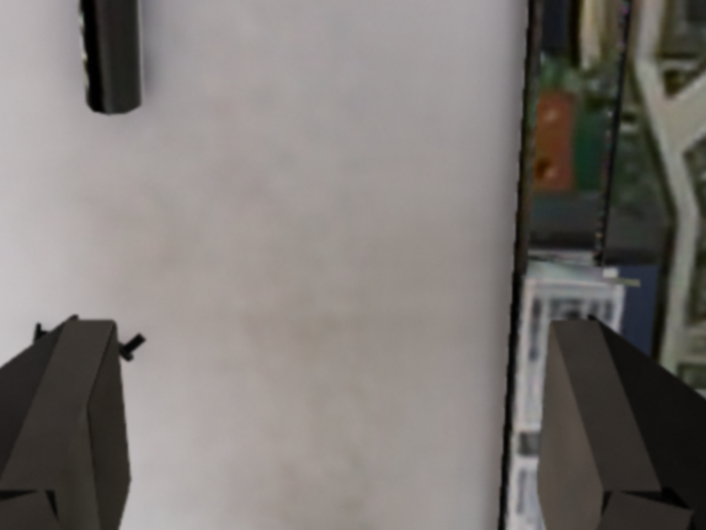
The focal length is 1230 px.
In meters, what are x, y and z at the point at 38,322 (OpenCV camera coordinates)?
(-0.060, 0.011, 0.233)

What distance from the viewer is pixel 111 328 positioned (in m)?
0.157

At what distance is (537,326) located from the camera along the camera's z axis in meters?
0.202

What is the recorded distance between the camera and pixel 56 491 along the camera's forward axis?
0.418ft

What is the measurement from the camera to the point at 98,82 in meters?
0.197

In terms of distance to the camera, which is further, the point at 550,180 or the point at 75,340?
the point at 550,180

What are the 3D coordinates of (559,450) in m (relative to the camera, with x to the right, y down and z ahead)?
(0.026, 0.023, 0.153)

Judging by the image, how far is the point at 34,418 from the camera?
0.138 metres

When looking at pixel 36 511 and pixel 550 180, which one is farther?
pixel 550 180

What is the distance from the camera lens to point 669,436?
137 mm

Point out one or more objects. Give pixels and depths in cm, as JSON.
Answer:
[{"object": "black screwdriver", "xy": [118, 72], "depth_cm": 19.6}]

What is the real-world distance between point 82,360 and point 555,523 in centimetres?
6.2

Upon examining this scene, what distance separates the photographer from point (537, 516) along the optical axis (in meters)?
0.223

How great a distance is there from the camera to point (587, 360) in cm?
15.0

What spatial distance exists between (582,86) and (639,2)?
0.016 metres

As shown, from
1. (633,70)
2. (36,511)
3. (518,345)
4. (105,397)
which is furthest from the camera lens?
(518,345)
